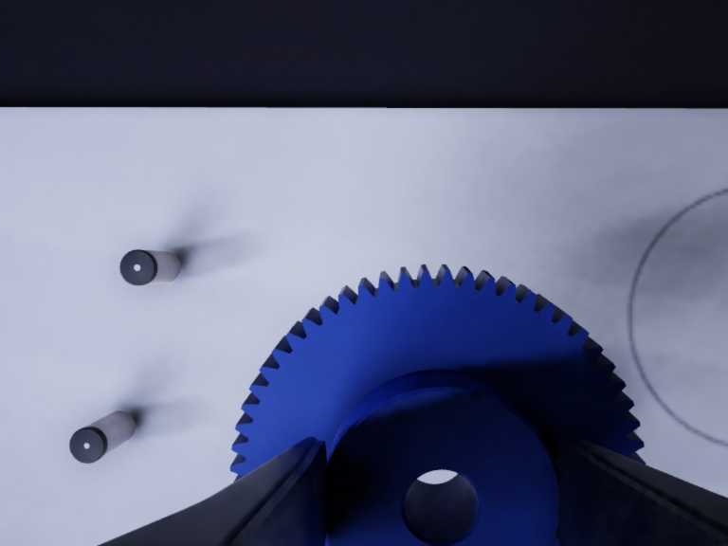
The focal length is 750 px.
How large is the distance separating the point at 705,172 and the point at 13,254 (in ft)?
0.542

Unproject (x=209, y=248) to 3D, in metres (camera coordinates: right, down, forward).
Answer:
(-0.037, -0.006, 0.179)

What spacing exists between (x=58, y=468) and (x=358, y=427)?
11.2 cm

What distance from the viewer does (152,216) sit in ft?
0.590

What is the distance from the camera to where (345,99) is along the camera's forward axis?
18.4cm

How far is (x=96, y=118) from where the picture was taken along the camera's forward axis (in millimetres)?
180

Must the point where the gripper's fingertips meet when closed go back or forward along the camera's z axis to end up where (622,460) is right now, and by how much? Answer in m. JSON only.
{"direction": "back", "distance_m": 0.022}

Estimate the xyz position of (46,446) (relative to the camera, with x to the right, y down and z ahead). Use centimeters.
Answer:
(-7.6, 4.2, 18.2)

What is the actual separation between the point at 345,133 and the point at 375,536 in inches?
4.03

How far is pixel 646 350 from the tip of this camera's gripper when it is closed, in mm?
92

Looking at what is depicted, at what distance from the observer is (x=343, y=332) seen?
0.361ft

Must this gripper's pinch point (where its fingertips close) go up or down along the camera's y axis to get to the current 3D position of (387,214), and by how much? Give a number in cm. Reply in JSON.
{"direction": "up", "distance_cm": 4.0}

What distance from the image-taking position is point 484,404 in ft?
0.327

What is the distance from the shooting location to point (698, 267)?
0.571 feet

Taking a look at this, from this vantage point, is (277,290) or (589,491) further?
(277,290)

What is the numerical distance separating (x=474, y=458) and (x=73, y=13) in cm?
15.1

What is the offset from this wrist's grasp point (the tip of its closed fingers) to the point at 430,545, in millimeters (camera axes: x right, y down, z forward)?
(-1, 11, -2)

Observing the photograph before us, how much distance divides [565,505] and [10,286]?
5.58 inches

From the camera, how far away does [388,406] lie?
3.94 inches

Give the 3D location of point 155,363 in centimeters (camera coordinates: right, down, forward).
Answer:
(-4.9, 2.2, 18.0)

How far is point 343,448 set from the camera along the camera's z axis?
101mm

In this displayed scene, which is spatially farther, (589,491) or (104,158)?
(104,158)

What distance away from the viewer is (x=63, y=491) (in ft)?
0.596

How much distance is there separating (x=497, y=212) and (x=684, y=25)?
0.066 m

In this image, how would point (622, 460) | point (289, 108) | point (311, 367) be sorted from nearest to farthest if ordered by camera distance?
point (622, 460)
point (311, 367)
point (289, 108)

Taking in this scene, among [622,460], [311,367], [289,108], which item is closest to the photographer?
[622,460]

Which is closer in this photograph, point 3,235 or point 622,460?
point 622,460
